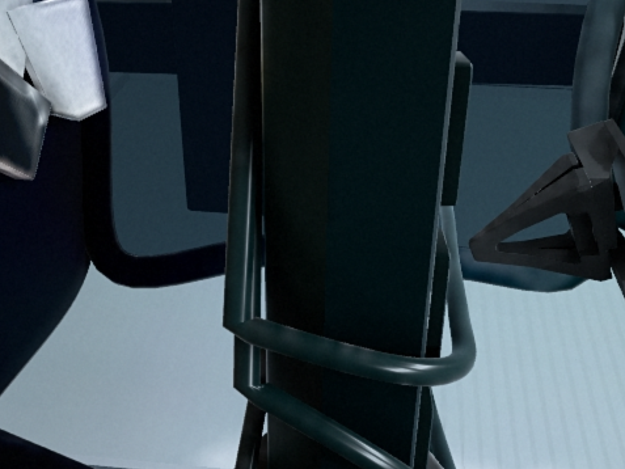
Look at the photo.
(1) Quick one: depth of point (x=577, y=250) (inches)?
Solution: Approx. 15.3in
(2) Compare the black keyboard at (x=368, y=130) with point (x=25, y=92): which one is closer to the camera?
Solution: The black keyboard at (x=368, y=130)
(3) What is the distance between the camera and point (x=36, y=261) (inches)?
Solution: Approx. 25.3in
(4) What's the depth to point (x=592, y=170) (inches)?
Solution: Approx. 14.1in
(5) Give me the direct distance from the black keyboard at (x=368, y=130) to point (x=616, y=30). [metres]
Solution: Approx. 0.682m
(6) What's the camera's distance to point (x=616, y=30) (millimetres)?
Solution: Approx. 645mm
